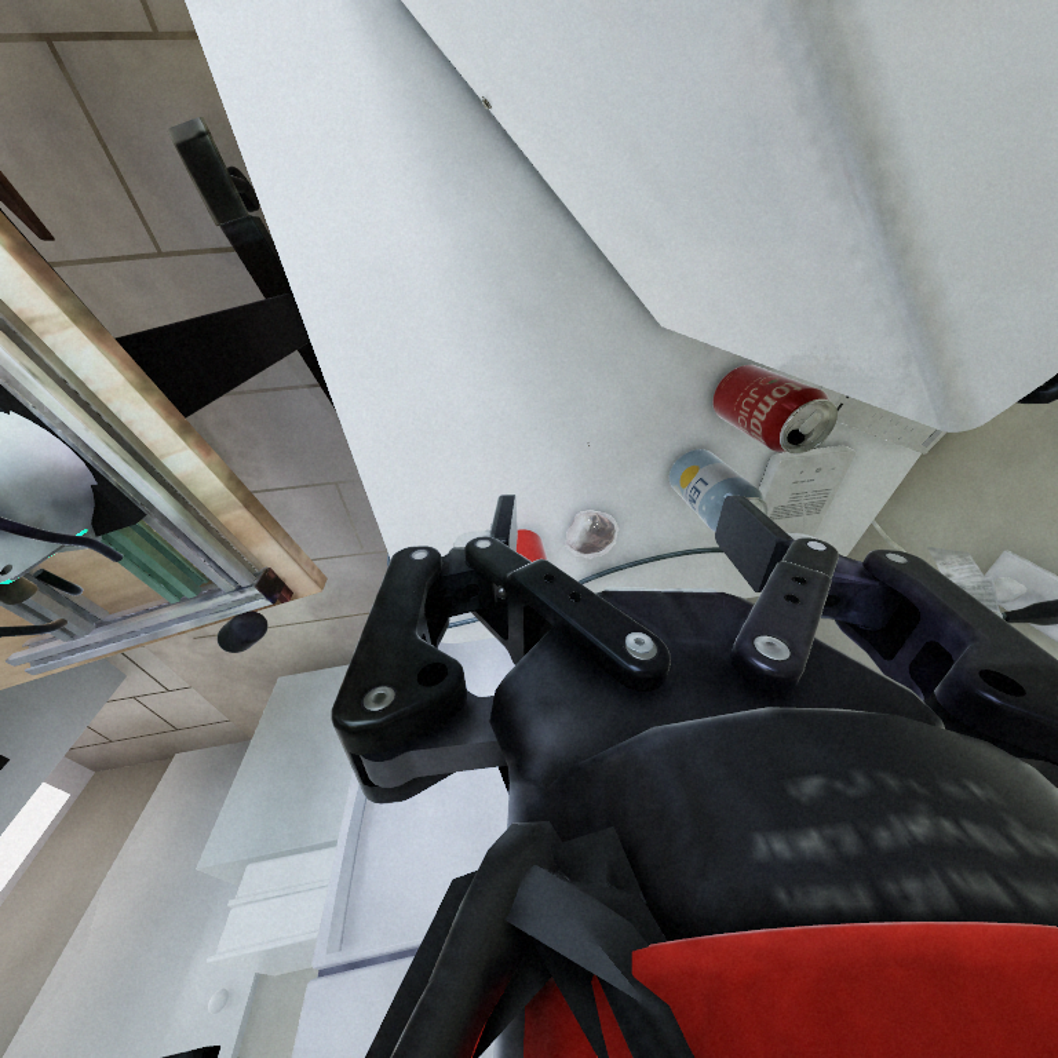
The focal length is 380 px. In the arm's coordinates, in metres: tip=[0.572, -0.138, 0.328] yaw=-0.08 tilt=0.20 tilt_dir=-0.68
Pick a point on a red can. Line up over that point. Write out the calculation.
Red can: pixel (770, 404)
Going straight down, the gripper lands at: (525, 357)
Error right in the picture ~ 0.231 m
Error up in the picture ~ -0.031 m
Picture right, in the arm's axes = (cos(yaw), sin(yaw)) = (cos(-0.08), sin(-0.08)) = (0.997, -0.080)
Picture up, in the arm's axes = (-sin(yaw), cos(yaw)) = (0.080, 0.997)
Move = error right * picture right + error up * picture up = 0.231 * (0.997, -0.080) + (-0.031) * (0.080, 0.997) = (0.228, -0.049) m
Goal = tip + move = (0.572, -0.138) + (0.228, -0.049) = (0.800, -0.187) m
Distance to move = sqrt(0.228**2 + (-0.049)**2) = 0.233 m
Lined up already (within 0.02 m)? 0.233 >= 0.02, so no
